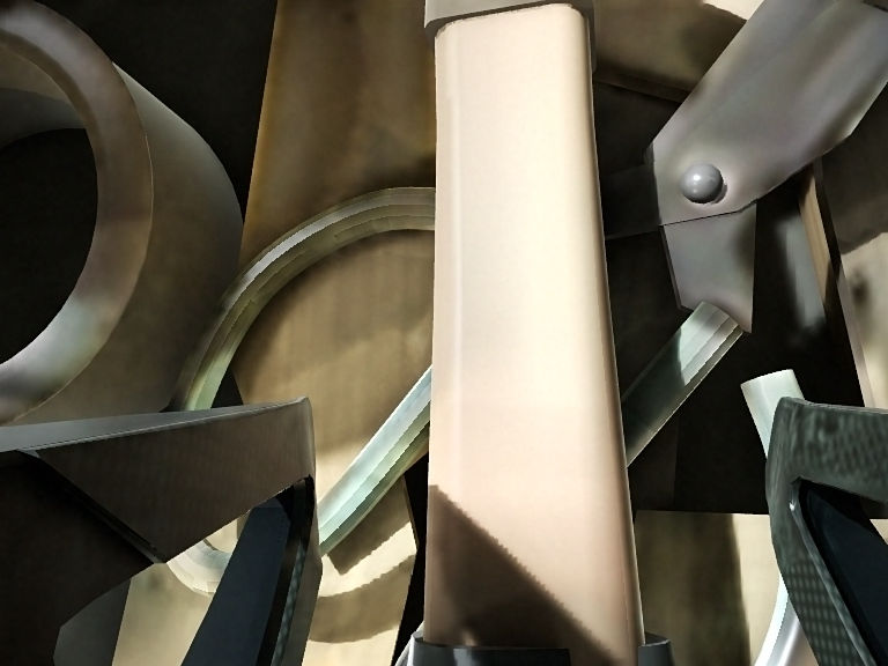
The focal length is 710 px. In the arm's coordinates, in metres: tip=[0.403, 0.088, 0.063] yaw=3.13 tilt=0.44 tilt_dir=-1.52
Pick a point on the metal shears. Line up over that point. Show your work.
Metal shears: pixel (707, 209)
Where the gripper would land: (531, 442)
Gap right in the picture ≈ 0.037 m
Gap up in the picture ≈ 0.043 m
Picture right, in the arm's axes = (cos(yaw), sin(yaw)) = (cos(3.13), sin(3.13)) = (-1.000, 0.012)
Picture up, in the arm's axes = (-sin(yaw), cos(yaw)) = (-0.012, -1.000)
Move = gap right * picture right + gap up * picture up = 0.037 * (-1.000, 0.012) + 0.043 * (-0.012, -1.000) = (-0.038, -0.043) m
New position = tip + move = (0.403, 0.088) + (-0.038, -0.043) = (0.365, 0.045) m
Length of the move = sqrt((-0.038)^2 + (-0.043)^2) = 0.057 m
Already lined up (within 0.02 m)? 0.057 >= 0.02, so no
